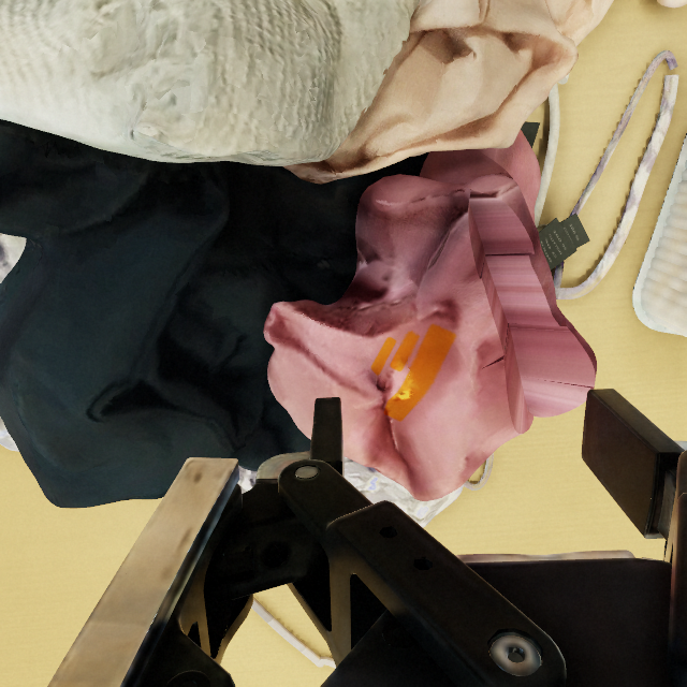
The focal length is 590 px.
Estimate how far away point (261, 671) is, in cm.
46.1
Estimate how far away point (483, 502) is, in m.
0.413
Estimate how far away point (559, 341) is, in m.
0.271
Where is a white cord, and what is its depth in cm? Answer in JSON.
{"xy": [554, 116], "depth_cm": 32.0}
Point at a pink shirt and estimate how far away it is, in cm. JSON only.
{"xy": [399, 342], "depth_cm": 25.8}
